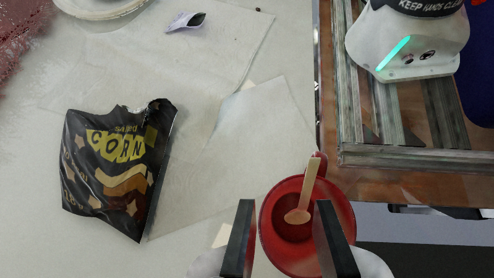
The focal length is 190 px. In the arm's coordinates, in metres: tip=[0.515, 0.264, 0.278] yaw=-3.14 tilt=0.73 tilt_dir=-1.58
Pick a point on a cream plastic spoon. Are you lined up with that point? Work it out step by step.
Cream plastic spoon: pixel (308, 184)
Where the gripper would land if lowered vertically: (277, 208)
Offset right in the picture ≈ 0.028 m
Offset up in the picture ≈ 0.023 m
Picture right, in the arm's axes = (cos(yaw), sin(yaw)) = (cos(-3.14), sin(-3.14)) = (-1.000, -0.002)
Picture up, in the arm's axes = (-sin(yaw), cos(yaw)) = (0.002, -1.000)
Move = offset right × picture right + offset up × picture up = 0.028 × (-1.000, -0.002) + 0.023 × (0.002, -1.000) = (-0.028, -0.023) m
Goal = tip + move = (0.515, 0.264) + (-0.028, -0.023) = (0.487, 0.241) m
Distance to move = √((-0.028)² + (-0.023)²) = 0.036 m
Lined up (within 0.02 m)? 0.036 ≥ 0.02, so no
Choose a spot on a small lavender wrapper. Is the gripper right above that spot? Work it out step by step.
Small lavender wrapper: pixel (179, 21)
Where the gripper would land if lowered vertically: (277, 208)
Offset right in the picture ≈ -0.188 m
Offset up in the picture ≈ 0.340 m
Picture right, in the arm's axes = (cos(yaw), sin(yaw)) = (cos(-3.14), sin(-3.14)) = (-1.000, -0.002)
Picture up, in the arm's axes = (-sin(yaw), cos(yaw)) = (0.002, -1.000)
Move = offset right × picture right + offset up × picture up = -0.188 × (-1.000, -0.002) + 0.340 × (0.002, -1.000) = (0.189, -0.340) m
Goal = tip + move = (0.515, 0.264) + (0.189, -0.340) = (0.704, -0.076) m
Distance to move = √(0.189² + (-0.340)²) = 0.389 m
Lined up (within 0.02 m)? 0.389 ≥ 0.02, so no
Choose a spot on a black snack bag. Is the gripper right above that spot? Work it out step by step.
Black snack bag: pixel (113, 188)
Where the gripper would land if lowered vertically: (277, 208)
Offset right in the picture ≈ -0.214 m
Offset up in the picture ≈ 0.024 m
Picture right, in the arm's axes = (cos(yaw), sin(yaw)) = (cos(-3.14), sin(-3.14)) = (-1.000, -0.002)
Picture up, in the arm's axes = (-sin(yaw), cos(yaw)) = (0.002, -1.000)
Move = offset right × picture right + offset up × picture up = -0.214 × (-1.000, -0.002) + 0.024 × (0.002, -1.000) = (0.214, -0.024) m
Goal = tip + move = (0.515, 0.264) + (0.214, -0.024) = (0.729, 0.240) m
Distance to move = √(0.214² + (-0.024)²) = 0.215 m
Lined up (within 0.02 m)? 0.215 ≥ 0.02, so no
